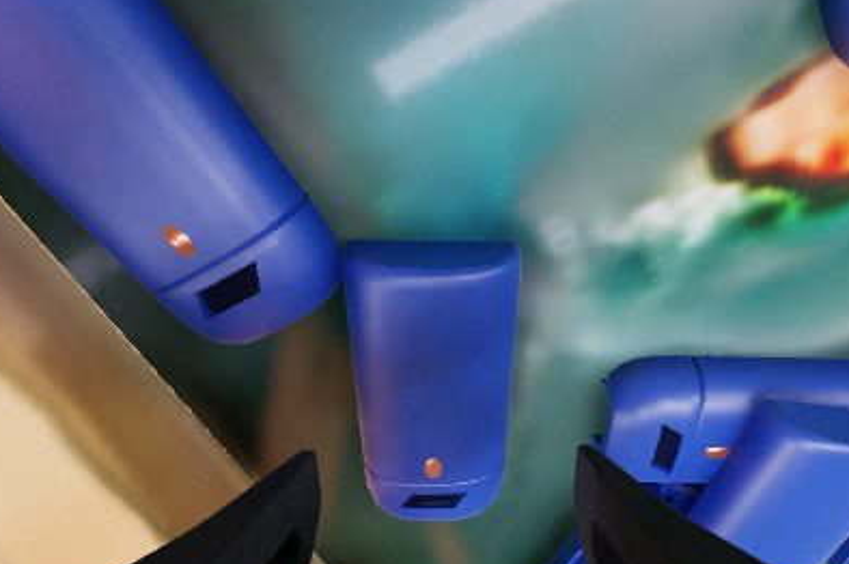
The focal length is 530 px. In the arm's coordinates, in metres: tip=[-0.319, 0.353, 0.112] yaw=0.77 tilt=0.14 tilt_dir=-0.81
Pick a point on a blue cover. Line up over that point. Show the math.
Blue cover: at (444, 360)
Going straight down, the gripper lands at: (450, 397)
Gap right in the picture ≈ -0.002 m
Gap up in the picture ≈ 0.011 m
Picture right, in the arm's axes = (cos(yaw), sin(yaw)) = (cos(0.77), sin(0.77)) = (0.718, 0.696)
Picture up, in the arm's axes = (-sin(yaw), cos(yaw)) = (-0.696, 0.718)
Move = gap right × picture right + gap up × picture up = -0.002 × (0.718, 0.696) + 0.011 × (-0.696, 0.718) = (-0.009, 0.007) m
New position = tip + move = (-0.319, 0.353) + (-0.009, 0.007) = (-0.328, 0.360) m
Distance to move = √((-0.009)² + 0.007²) = 0.011 m
Already lined up (within 0.02 m)? 0.011 < 0.02, so yes
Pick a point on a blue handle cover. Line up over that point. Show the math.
Blue handle cover: at (690, 397)
Going straight down, the gripper lands at: (450, 397)
Gap right in the picture ≈ 0.064 m
Gap up in the picture ≈ -0.005 m
Picture right, in the arm's axes = (cos(yaw), sin(yaw)) = (cos(0.77), sin(0.77)) = (0.718, 0.696)
Picture up, in the arm's axes = (-sin(yaw), cos(yaw)) = (-0.696, 0.718)
Move = gap right × picture right + gap up × picture up = 0.064 × (0.718, 0.696) + (-0.005) × (-0.696, 0.718) = (0.049, 0.041) m
New position = tip + move = (-0.319, 0.353) + (0.049, 0.041) = (-0.270, 0.394) m
Distance to move = √(0.049² + 0.041²) = 0.064 m
Already lined up (within 0.02 m)? 0.064 ≥ 0.02, so no
